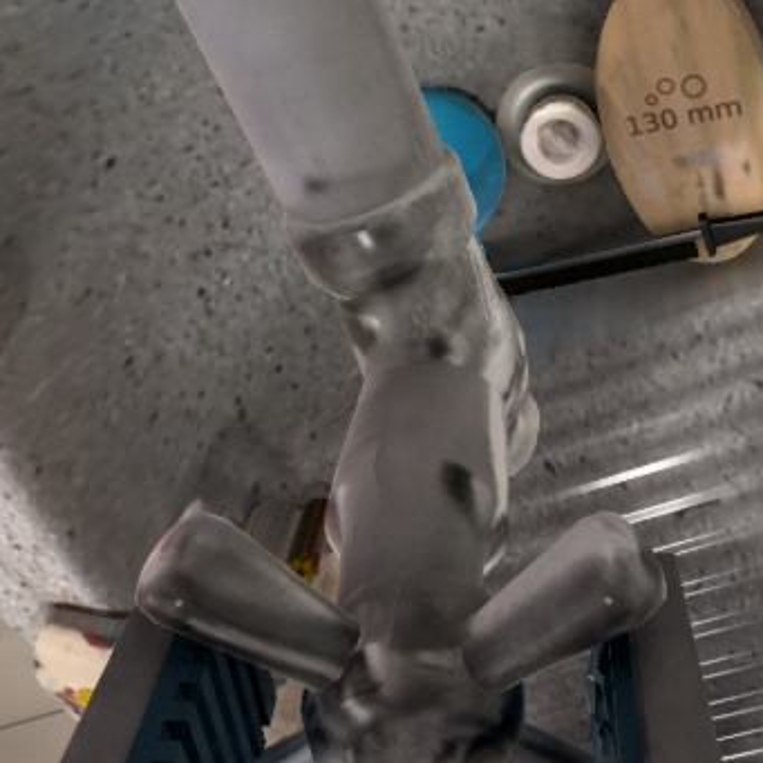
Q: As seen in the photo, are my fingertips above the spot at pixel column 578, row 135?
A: no
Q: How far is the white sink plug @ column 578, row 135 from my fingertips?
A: 34.5 cm
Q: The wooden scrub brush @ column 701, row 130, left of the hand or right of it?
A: right
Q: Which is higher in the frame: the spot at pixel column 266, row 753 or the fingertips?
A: the fingertips
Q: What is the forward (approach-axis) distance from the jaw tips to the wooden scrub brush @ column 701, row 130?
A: 30.1 cm
